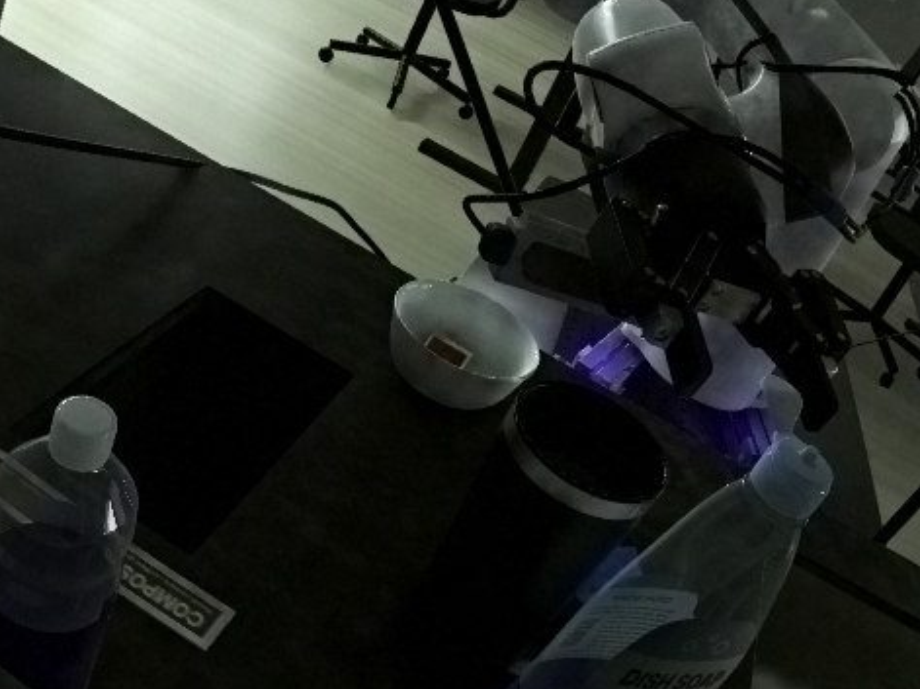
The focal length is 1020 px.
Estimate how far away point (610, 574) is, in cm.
63.4
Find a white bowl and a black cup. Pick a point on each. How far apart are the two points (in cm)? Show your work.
White bowl: pixel (438, 299), depth ≈ 80.3 cm
Black cup: pixel (594, 477), depth ≈ 53.8 cm
Gap in the image plane ≈ 12.4 cm
Depth gap = 80.3 - 53.8 = 26.5 cm
Distance = √(gap in the image plane² + depth gap²) = √(12.4² + 26.5²) = 29.3 cm
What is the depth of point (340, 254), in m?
0.876
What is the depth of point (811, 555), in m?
0.784
